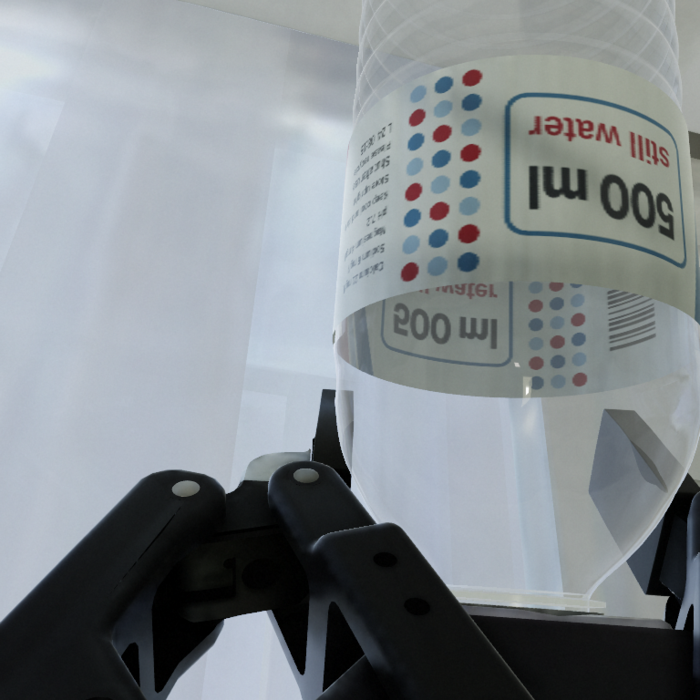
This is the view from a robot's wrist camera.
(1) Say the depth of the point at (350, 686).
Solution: 8 centimetres.
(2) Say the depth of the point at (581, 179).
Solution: 11 centimetres.
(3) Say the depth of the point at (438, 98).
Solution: 12 centimetres.
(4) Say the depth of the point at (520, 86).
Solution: 12 centimetres.
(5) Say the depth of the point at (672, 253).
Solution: 11 centimetres.
